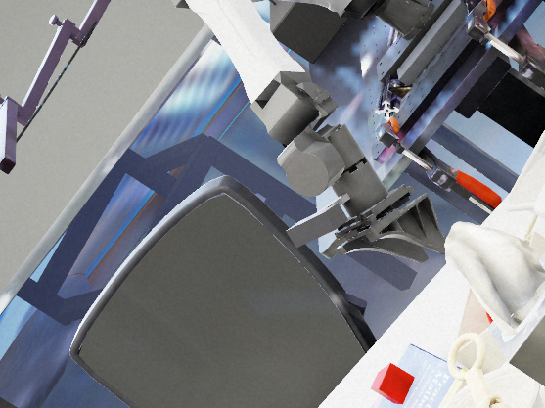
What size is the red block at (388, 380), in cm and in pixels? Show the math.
Real size ≈ 4.6 cm
Edges: (377, 373), (408, 392)
Size in pixels = √((408 − 377)² + (392 − 373)²) = 36 px
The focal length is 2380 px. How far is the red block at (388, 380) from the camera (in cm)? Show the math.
Depth = focal length × real size / size in pixels = 2380 × 4.6 / 36 = 304.1 cm
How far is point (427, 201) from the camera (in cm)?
296.5
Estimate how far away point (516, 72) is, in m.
3.29
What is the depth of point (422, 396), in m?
2.95
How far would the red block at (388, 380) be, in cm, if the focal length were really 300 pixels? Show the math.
Depth = focal length × real size / size in pixels = 300 × 4.6 / 36 = 38.3 cm
